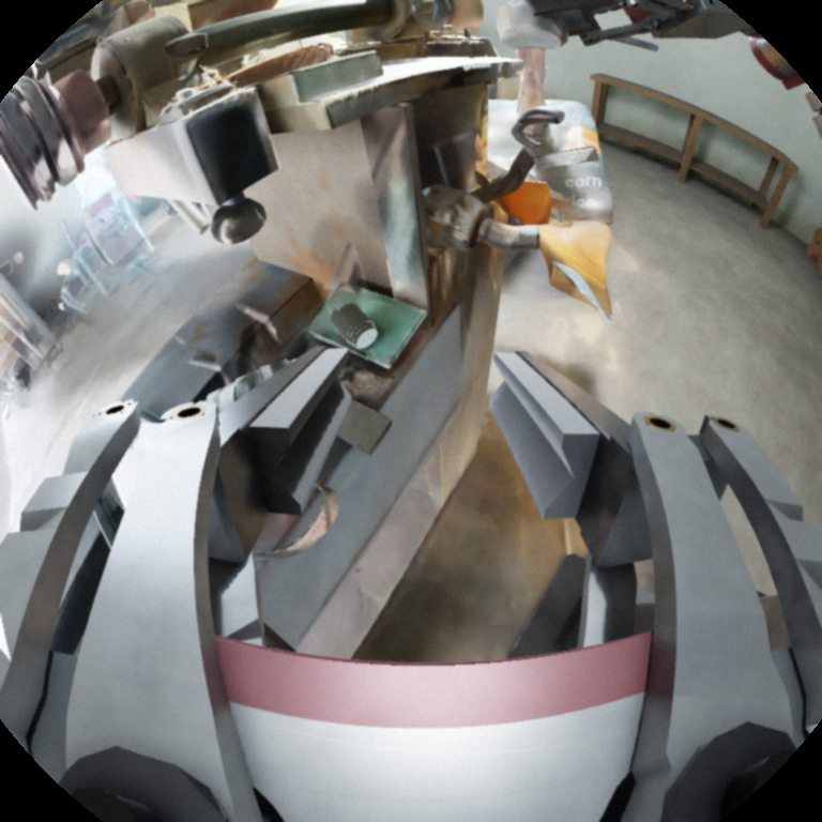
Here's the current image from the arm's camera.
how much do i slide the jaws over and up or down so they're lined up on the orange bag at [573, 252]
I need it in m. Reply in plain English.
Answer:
Relative to where the gripper currently aims, the orange bag at [573, 252] lies 0.225 m right and 0.077 m up.
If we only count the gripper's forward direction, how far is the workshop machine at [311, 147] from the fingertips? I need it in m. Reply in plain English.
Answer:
Counting only the direction the gripper points, the workshop machine is ahead of the jaw tips by 0.227 m.
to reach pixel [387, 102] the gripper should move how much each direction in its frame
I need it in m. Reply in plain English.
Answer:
The end effector reaches pixel [387, 102] with its fingertips after moving 0.020 m left, 0.155 m up and 0.114 m forward.
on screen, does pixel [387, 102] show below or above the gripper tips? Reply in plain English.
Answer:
Pixel [387, 102] appears above the gripper tips in the picture.
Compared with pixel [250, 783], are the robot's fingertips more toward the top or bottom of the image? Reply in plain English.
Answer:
The robot's fingertips are closer to the top edge than pixel [250, 783].
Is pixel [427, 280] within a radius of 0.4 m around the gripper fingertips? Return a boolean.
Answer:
True
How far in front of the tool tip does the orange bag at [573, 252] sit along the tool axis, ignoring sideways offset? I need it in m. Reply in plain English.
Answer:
Only counting the approach direction, the orange bag at [573, 252] is forward of the fingertip plane by 0.378 m.
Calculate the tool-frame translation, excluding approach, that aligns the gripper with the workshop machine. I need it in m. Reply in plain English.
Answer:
For the TCP to aim directly at the workshop machine, the required in-plane correction is 0.102 m left and 0.168 m up.
